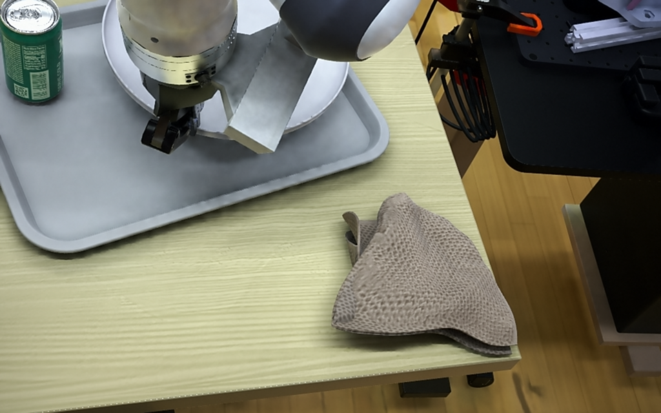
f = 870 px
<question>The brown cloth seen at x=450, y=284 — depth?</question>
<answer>33.5 in</answer>
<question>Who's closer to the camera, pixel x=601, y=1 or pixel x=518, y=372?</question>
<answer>Pixel x=601, y=1</answer>
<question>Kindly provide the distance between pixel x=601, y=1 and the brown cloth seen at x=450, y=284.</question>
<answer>18.5 in</answer>
